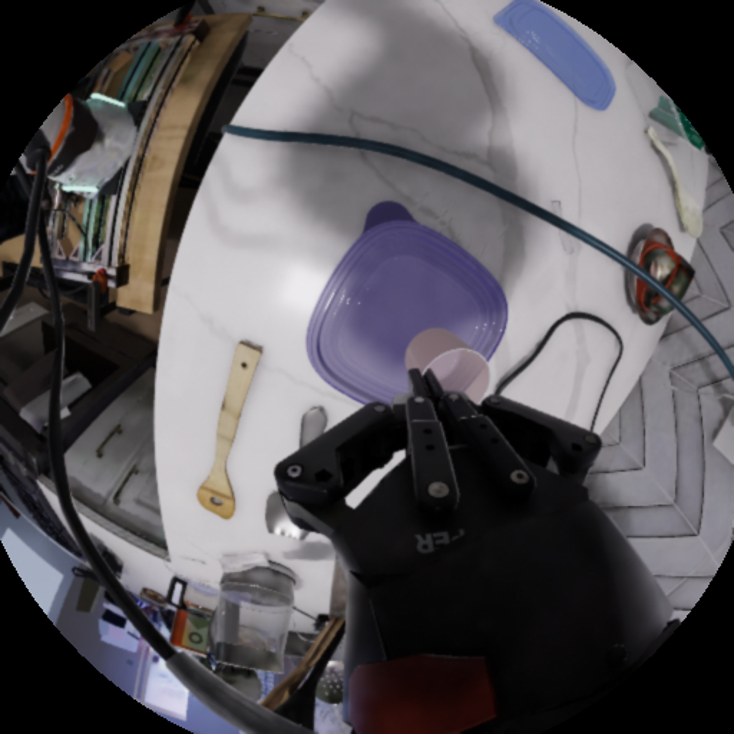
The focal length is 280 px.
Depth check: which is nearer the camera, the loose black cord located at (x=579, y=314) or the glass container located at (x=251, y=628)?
The loose black cord, by the look of it.

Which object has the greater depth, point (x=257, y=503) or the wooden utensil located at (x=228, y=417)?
point (x=257, y=503)

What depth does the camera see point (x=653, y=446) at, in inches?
9.9 inches, roughly.

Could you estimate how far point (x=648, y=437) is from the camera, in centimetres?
It's roughly 26.4 centimetres from the lens.

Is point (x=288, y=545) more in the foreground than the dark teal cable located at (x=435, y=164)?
No.

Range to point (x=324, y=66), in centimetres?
Approximately 13.5 centimetres.

